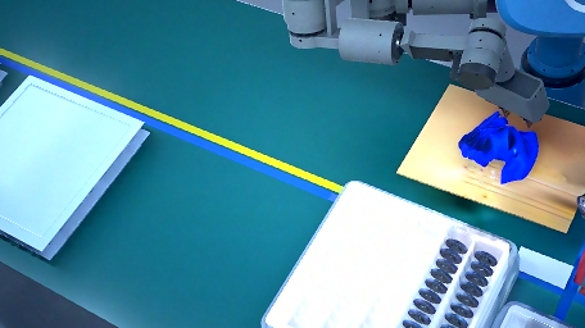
### quick check: the blue cloth at (525, 154) or the spot at pixel (389, 45) closer to cam?
A. the spot at pixel (389, 45)
B. the blue cloth at (525, 154)
A. the spot at pixel (389, 45)

### Would you say the spot at pixel (522, 37) or the white paper at (540, 263) is farther from the camera?
A. the white paper at (540, 263)
B. the spot at pixel (522, 37)
B. the spot at pixel (522, 37)

### The spot at pixel (440, 51) vs the spot at pixel (432, 142), which is nearer the lens?
A. the spot at pixel (440, 51)
B. the spot at pixel (432, 142)
A. the spot at pixel (440, 51)

### I need the actual distance from the tan board at (556, 200) to the spot at pixel (389, 45), not the on-screen one.
A. 0.50 m
B. 0.22 m
C. 0.33 m
D. 0.15 m
A. 0.50 m

### which is nearer, the spot at pixel (71, 145) or the spot at pixel (542, 113)
A. the spot at pixel (71, 145)
B. the spot at pixel (542, 113)
B. the spot at pixel (542, 113)

### What's the 3D distance the spot at pixel (440, 51) to the blue cloth at (525, 154)?
A. 1.36 m
B. 0.73 m
C. 0.39 m
D. 2.54 m
C. 0.39 m

### How far is the tan board at (556, 200) from where the picture was taken?
A. 3.02 m
B. 1.51 m
B. 1.51 m

### please estimate depth for the spot at pixel (521, 151)
A. 0.70 m
B. 1.53 m
B. 1.53 m

